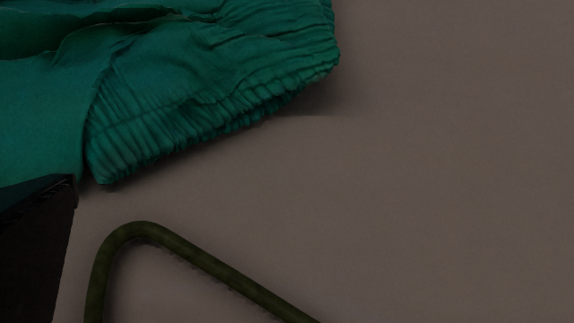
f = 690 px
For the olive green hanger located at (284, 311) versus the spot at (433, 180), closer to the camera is the olive green hanger located at (284, 311).
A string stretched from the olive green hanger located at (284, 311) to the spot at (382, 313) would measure 2.4 cm.
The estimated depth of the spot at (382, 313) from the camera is 16.2 cm.
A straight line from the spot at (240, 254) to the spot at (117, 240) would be 2.9 cm long.
